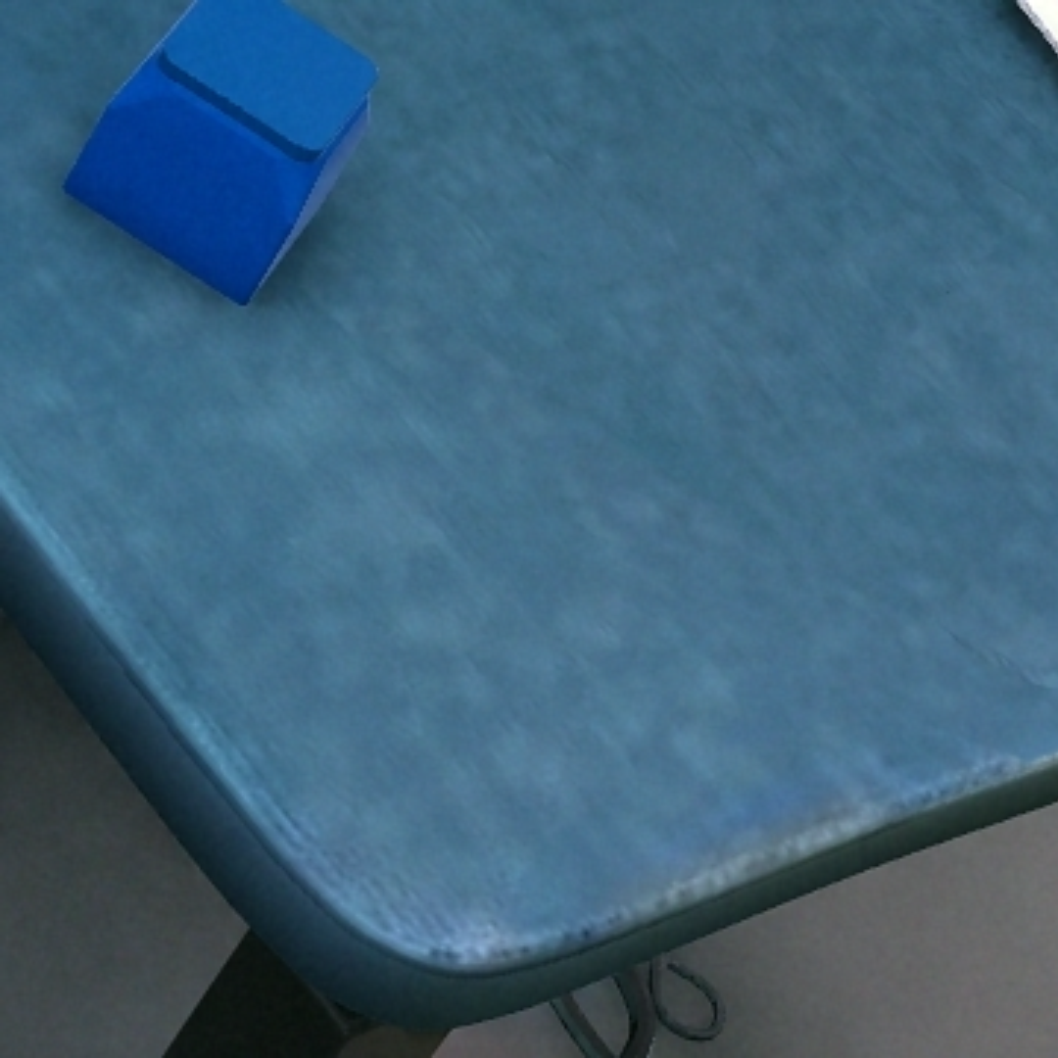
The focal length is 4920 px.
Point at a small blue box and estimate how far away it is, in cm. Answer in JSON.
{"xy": [224, 86], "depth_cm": 141.2}
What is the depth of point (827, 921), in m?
2.590
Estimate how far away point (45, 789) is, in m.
2.374
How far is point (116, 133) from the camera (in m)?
1.421
